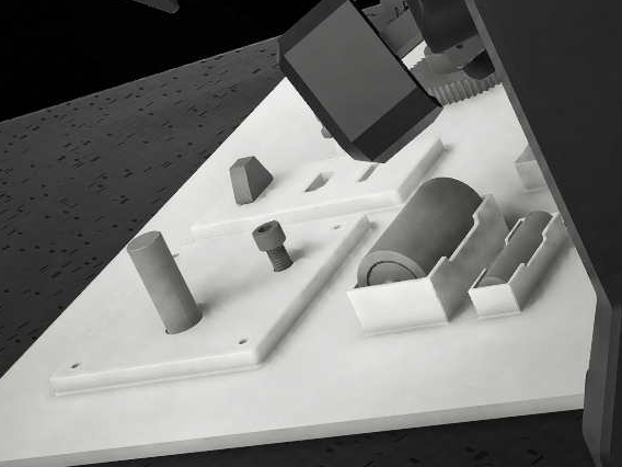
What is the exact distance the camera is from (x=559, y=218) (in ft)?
2.931

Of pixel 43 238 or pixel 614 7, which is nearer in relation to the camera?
pixel 614 7

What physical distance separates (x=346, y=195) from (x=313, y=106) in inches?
5.63

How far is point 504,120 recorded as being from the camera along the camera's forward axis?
104.2cm

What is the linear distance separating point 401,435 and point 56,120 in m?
0.585

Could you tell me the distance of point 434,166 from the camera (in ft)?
3.367

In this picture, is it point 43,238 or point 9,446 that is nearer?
point 9,446

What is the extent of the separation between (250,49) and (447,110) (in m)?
0.263

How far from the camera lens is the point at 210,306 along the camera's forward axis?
969mm

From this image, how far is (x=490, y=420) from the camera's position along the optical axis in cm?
80.9

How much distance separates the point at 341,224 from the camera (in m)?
0.990

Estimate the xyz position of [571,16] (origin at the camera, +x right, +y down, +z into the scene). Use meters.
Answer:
(0.052, -0.043, 0.454)

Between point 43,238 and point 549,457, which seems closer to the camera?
point 549,457

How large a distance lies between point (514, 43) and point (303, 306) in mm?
495

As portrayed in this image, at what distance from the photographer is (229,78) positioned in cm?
129.1

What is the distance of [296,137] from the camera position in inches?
44.89

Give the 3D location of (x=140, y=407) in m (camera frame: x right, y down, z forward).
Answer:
(-0.069, 0.071, 0.928)
